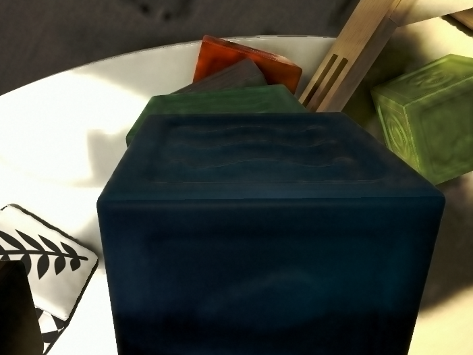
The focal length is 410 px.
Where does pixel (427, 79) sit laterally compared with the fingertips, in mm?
For pixel (427, 79): 112 mm to the right.
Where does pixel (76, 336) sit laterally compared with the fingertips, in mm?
For pixel (76, 336): 128 mm to the left.
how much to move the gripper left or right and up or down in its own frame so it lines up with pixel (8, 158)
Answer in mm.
The gripper should go 152 mm to the left and 48 mm down.
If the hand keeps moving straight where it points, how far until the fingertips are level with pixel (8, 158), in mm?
Pixel (8, 158) is 194 mm ahead.
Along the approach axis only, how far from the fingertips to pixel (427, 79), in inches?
6.5 in from the fingertips.
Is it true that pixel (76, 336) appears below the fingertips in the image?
Yes.
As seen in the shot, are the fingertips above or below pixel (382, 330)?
In the shot, the fingertips are above pixel (382, 330).
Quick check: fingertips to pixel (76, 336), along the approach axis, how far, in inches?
I'd say 7.6 in.
